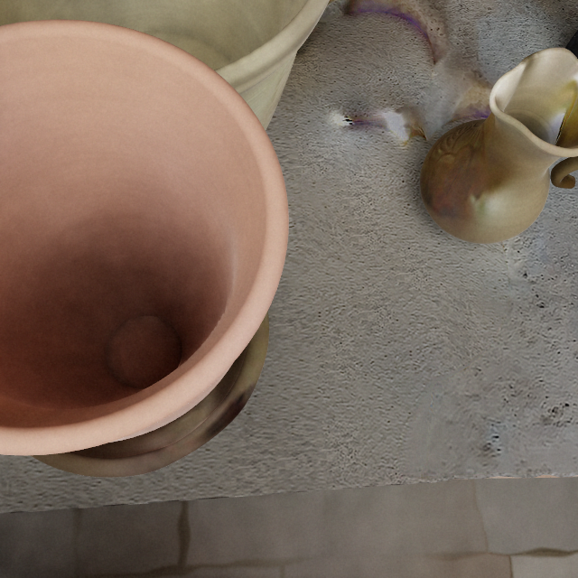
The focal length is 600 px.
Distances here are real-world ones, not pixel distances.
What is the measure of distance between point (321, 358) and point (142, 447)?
11.19 inches

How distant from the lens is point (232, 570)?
34.82 inches

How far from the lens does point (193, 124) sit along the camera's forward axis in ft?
1.250

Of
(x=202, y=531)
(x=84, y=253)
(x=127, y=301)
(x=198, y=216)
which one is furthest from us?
(x=202, y=531)

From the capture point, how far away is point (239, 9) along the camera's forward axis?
0.790 metres

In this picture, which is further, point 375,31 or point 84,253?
point 375,31

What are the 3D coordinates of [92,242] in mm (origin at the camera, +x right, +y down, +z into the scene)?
(-187, -44, 569)

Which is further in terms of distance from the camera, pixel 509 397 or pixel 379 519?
pixel 379 519

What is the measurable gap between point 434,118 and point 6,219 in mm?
646

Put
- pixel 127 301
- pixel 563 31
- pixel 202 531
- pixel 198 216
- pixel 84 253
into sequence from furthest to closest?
pixel 563 31 > pixel 202 531 > pixel 127 301 > pixel 84 253 > pixel 198 216

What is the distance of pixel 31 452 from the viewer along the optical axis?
0.924 ft

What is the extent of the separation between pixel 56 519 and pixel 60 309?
0.446 metres

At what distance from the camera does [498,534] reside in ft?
3.073

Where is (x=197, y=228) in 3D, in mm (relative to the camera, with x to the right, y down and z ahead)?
(-78, -52, 509)

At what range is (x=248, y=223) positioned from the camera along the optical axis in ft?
1.174

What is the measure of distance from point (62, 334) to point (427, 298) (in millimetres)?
463

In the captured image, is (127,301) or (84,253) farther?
(127,301)

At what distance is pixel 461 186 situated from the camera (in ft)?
2.417

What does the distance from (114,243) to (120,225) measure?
0.106ft

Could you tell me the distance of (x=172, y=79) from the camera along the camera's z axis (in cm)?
36.5

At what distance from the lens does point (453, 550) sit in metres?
0.923

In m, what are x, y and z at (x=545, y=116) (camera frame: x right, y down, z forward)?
(0.301, -0.202, 0.701)

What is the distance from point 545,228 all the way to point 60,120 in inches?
27.08
